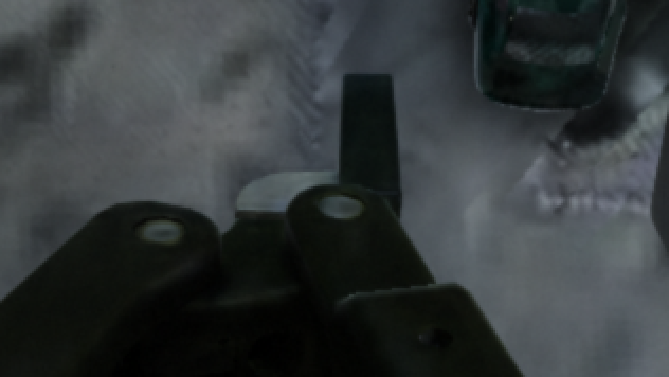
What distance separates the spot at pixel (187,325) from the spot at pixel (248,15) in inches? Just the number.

4.4

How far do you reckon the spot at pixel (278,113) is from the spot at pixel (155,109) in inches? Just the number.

0.9

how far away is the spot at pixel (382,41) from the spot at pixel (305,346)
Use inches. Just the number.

4.2

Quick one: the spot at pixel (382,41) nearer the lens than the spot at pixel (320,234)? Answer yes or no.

no

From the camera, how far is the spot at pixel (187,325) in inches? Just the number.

4.6

